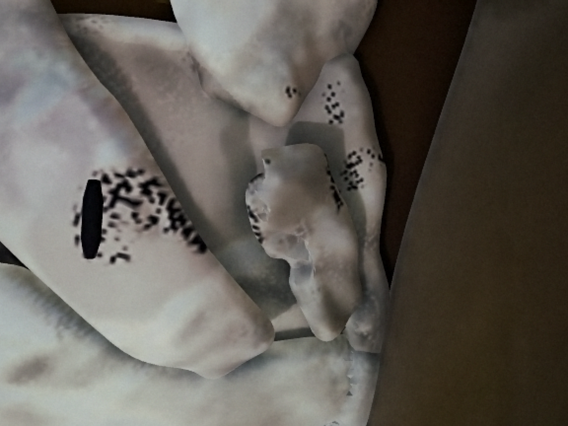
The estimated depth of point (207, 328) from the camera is 12.8 centimeters.
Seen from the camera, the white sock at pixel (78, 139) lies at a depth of 10.5 centimeters.
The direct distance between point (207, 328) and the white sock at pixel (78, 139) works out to 5.8 centimeters.
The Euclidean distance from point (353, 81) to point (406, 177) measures 4.4 centimeters.
